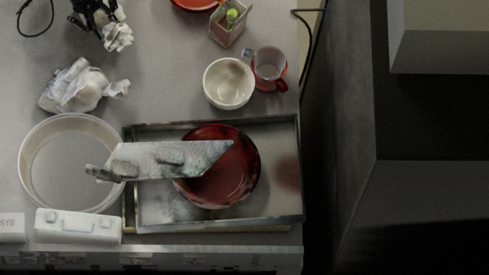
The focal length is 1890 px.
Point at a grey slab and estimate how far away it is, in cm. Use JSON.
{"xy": [143, 159], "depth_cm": 448.3}
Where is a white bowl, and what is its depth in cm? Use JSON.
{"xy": [225, 74], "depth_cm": 466.3}
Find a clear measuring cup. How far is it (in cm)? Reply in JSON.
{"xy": [275, 57], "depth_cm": 465.0}
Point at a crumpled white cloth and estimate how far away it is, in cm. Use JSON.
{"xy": [90, 85], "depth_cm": 457.7}
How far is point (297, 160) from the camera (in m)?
4.54
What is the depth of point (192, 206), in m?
4.50
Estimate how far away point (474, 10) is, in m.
3.69
